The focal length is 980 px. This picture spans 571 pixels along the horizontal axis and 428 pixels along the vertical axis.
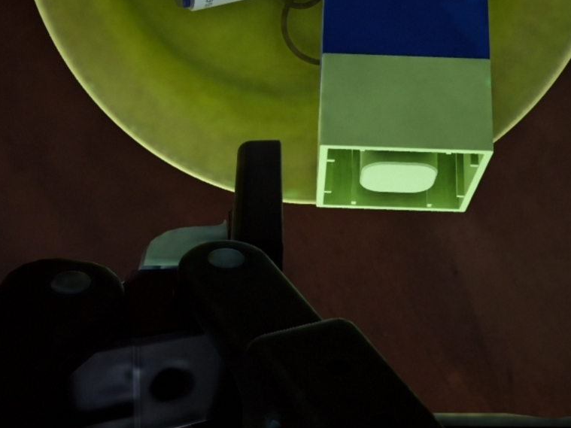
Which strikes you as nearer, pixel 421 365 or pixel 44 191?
pixel 44 191

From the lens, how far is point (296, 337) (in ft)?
0.33

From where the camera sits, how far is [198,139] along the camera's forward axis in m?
0.21

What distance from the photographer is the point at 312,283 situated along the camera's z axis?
0.27 metres

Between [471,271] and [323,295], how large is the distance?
1.70 inches

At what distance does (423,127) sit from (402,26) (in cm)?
2.1

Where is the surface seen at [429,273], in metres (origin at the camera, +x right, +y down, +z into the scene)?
(0.041, 0.017, 0.274)

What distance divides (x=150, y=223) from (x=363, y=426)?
0.575ft

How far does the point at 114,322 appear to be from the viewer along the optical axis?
0.373ft

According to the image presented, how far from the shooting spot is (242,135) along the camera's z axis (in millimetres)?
223

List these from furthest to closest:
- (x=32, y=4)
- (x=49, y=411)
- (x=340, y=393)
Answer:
(x=32, y=4), (x=49, y=411), (x=340, y=393)

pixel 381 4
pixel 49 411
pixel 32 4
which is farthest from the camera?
pixel 32 4

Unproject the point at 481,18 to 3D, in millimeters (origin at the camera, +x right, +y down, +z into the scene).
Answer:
(38, -38, 186)

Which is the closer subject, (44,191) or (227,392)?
(227,392)

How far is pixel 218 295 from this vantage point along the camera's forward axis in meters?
0.11

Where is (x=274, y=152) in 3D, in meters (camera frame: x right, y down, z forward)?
(-0.002, -0.010, 0.156)

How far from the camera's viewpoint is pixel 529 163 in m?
0.27

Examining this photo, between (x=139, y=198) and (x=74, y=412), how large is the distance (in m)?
0.14

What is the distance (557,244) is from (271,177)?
6.01 inches

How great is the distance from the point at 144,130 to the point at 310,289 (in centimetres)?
8.7

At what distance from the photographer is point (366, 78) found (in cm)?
18.2

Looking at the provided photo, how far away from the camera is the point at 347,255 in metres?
0.27
